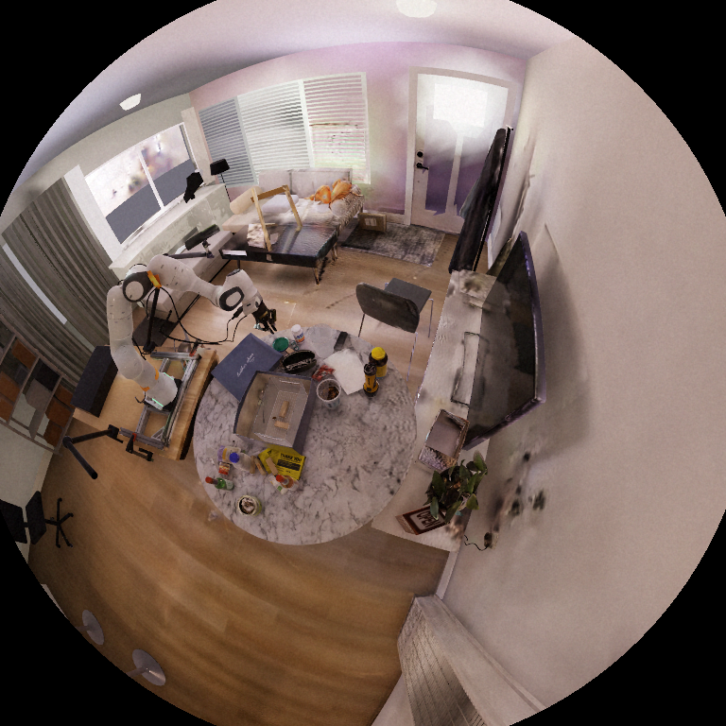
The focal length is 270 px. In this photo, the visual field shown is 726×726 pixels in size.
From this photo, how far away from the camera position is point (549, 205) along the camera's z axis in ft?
3.559

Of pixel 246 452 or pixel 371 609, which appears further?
pixel 371 609

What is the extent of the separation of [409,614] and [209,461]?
1419mm

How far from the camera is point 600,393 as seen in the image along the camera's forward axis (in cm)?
56.5

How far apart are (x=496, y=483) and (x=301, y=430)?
3.270 feet

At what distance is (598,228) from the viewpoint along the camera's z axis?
0.621 meters

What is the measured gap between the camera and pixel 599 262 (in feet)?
2.069

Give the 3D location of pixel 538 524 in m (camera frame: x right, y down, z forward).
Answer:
(0.592, 0.544, 0.660)

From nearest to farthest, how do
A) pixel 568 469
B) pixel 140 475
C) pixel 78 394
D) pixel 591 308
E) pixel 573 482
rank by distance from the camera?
pixel 573 482, pixel 568 469, pixel 591 308, pixel 78 394, pixel 140 475

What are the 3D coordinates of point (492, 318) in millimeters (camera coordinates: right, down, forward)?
(667, -230, 1261)

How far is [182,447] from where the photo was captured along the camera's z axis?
3.408 ft

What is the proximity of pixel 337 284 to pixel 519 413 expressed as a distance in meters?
2.299

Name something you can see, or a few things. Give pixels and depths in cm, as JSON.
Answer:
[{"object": "clear container", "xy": [266, 423], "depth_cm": 109.2}, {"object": "television", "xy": [516, 351], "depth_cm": 84.5}, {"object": "grey chair", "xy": [390, 301], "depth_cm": 147.2}, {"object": "long black box", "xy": [98, 378], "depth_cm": 112.3}]

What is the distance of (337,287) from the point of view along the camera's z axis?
8.648ft

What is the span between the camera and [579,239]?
2.554ft

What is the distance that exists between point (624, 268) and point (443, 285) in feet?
7.170

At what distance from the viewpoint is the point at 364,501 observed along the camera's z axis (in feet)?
3.075

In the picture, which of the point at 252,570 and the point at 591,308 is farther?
the point at 252,570
